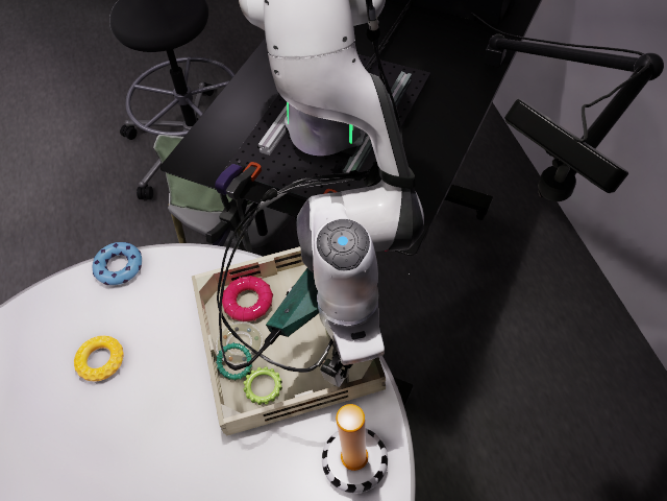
Query: what is distance of the orange post seen at (365, 466) to the camera
[meters] Roughly is fine. Digits only.
Result: 1.0
Query: Pick the farther one: the blue ring seen at (136, 253) or the high stool seen at (133, 30).
Result: high stool
Query: If you measured from the camera, would the lime green ring seen at (253, 396) or the point at (640, 142) be closer?
Result: lime green ring seen at (253, 396)
Query: Is the point at (471, 338) farther from the camera than the yellow-orange ring seen at (93, 377)? Yes or no?
Result: Yes.
Query: Please tell me the depth of the pinkish-red ring seen at (230, 304) as seen from the camera. [meters] Roughly is fine. Digits only.
Result: 1.2
